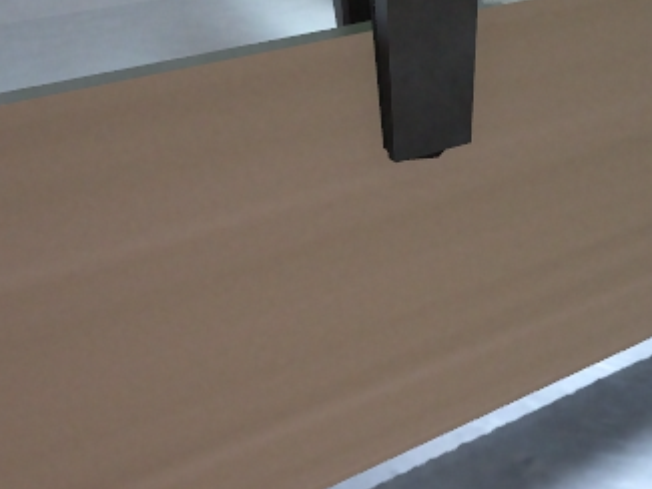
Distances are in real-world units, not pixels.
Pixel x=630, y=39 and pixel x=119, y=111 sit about 14.6 cm from each other.
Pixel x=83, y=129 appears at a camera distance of 11.7 cm.
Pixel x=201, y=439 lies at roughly 16.3 cm from the camera.
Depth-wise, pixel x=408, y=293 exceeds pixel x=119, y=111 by 4.9 cm.
